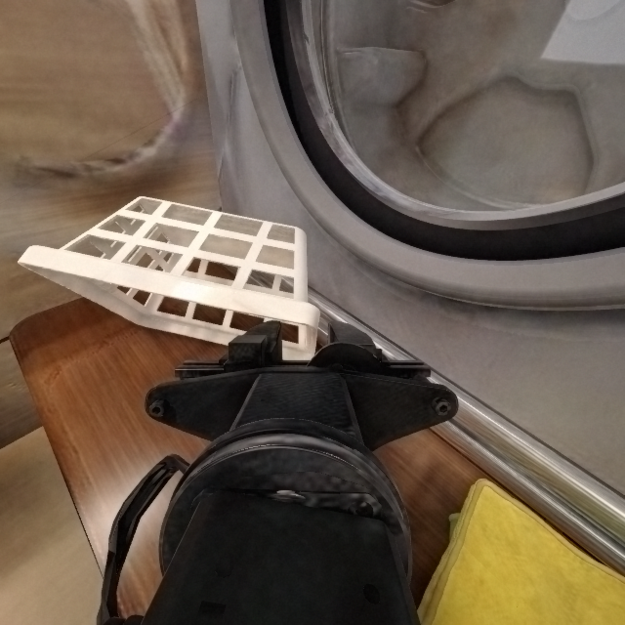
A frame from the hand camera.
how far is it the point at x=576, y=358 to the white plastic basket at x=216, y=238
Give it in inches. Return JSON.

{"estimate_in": 8.2}

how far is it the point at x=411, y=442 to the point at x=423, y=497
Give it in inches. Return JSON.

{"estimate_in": 1.2}

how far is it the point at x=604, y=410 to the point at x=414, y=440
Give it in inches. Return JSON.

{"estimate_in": 3.7}

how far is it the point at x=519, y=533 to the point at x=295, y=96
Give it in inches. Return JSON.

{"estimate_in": 9.6}

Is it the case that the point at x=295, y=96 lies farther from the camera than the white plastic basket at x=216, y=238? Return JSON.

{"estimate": false}

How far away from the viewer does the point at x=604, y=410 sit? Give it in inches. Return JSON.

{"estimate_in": 4.6}

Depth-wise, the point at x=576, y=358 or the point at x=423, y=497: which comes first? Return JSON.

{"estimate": "point at x=576, y=358"}

